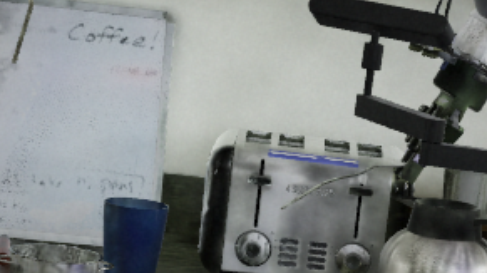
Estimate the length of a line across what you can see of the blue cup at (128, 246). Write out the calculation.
True span ≈ 7.6 cm
Edges: (103, 246), (161, 246)
Apparent span = 161 - 103 = 58 px
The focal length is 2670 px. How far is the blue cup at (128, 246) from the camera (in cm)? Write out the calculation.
Depth = focal length × true span / apparent span = 2670 × 7.6 / 58 = 349.9 cm
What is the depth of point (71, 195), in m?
3.852
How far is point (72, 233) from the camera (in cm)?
384.4
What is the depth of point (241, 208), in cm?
373.1
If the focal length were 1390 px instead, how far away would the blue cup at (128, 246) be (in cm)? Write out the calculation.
Depth = focal length × true span / apparent span = 1390 × 7.6 / 58 = 182.1 cm
